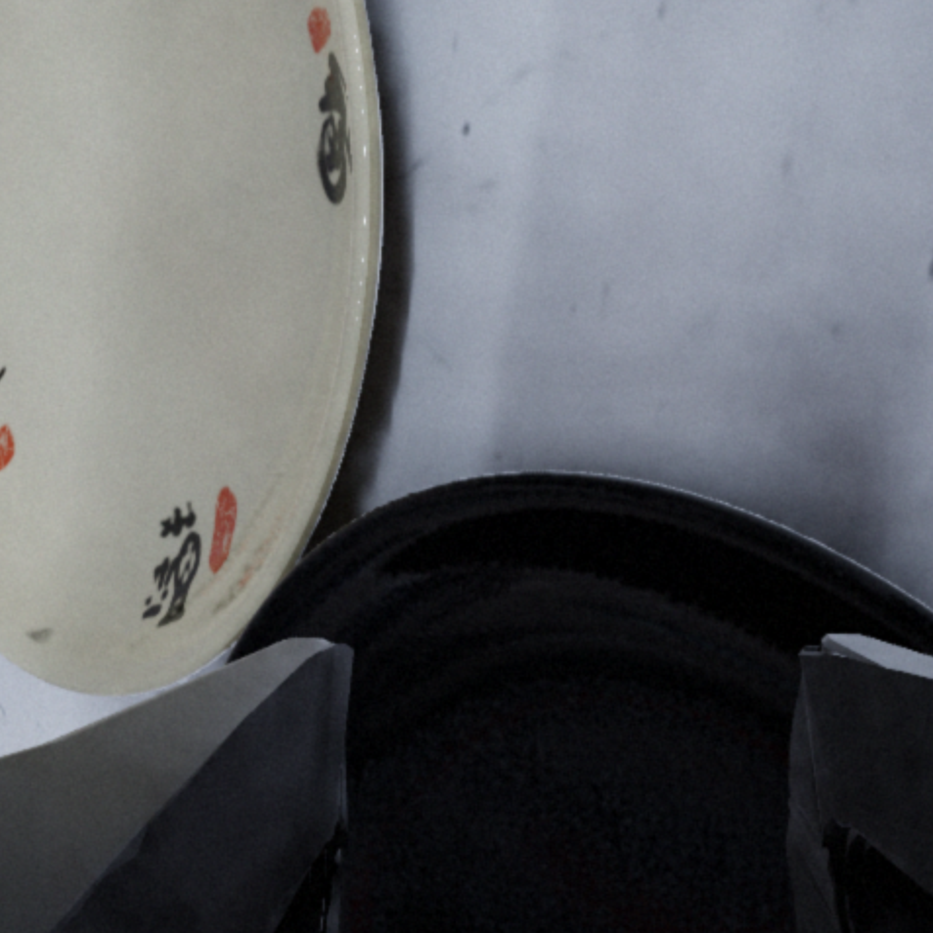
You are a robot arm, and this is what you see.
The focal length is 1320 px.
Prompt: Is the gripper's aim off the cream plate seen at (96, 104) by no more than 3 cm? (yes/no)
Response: no

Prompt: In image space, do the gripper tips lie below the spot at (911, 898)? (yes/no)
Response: no

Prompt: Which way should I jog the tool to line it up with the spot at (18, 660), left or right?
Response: left

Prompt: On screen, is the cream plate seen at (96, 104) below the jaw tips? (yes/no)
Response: no

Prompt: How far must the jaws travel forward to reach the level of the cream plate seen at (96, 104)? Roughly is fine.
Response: roughly 14 cm

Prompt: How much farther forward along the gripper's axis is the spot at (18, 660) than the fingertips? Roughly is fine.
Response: roughly 12 cm

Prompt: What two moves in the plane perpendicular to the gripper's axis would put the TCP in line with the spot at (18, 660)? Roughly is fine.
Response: left by 8 cm and down by 6 cm

